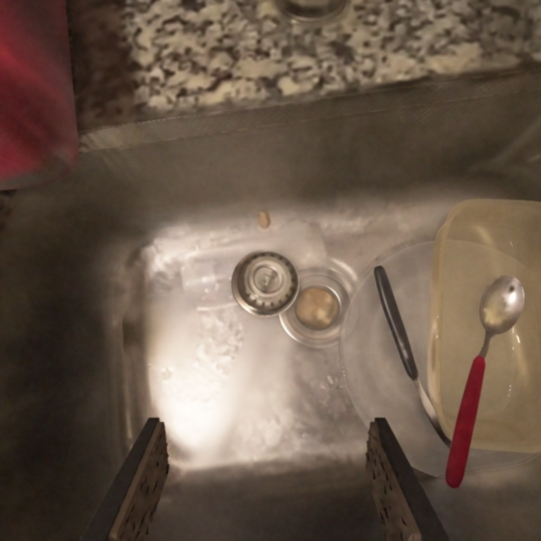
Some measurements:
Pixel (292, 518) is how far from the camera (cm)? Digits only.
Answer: 28.9
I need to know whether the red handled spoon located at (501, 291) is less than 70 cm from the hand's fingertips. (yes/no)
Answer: yes
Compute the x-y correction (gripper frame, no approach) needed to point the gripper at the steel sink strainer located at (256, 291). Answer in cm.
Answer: left 1.4, down 1.9
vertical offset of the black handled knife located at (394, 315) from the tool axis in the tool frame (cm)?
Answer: down 3.2
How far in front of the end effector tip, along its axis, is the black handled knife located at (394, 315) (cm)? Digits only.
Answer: 19.9
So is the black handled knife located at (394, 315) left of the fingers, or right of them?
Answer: right
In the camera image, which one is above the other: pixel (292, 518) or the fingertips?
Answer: the fingertips
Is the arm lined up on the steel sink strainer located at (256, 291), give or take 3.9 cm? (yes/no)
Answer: yes
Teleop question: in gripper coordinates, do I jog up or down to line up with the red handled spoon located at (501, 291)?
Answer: down
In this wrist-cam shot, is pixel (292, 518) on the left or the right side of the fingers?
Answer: right
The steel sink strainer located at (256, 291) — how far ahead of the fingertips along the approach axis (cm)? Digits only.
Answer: 22.9
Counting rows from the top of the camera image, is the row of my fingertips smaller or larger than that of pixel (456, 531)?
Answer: smaller
